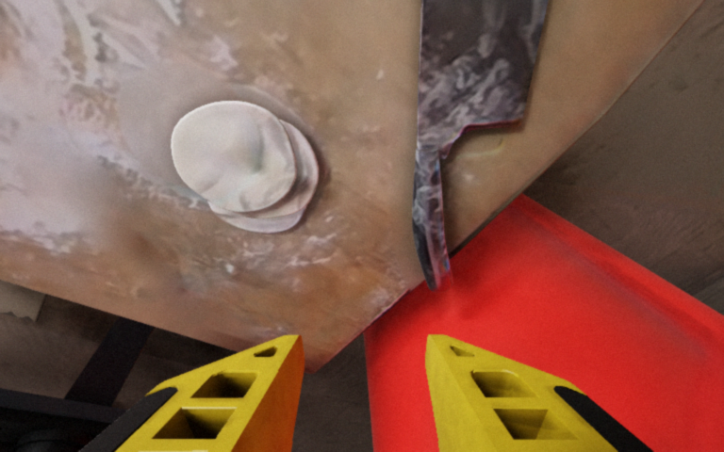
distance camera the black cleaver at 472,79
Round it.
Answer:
About 7 inches from the camera.
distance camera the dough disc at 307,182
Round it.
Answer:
About 8 inches from the camera.
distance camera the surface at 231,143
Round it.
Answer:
About 7 inches from the camera.
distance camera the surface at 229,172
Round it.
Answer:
About 7 inches from the camera.
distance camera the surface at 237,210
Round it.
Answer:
About 8 inches from the camera.
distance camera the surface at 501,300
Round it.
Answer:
About 11 inches from the camera.
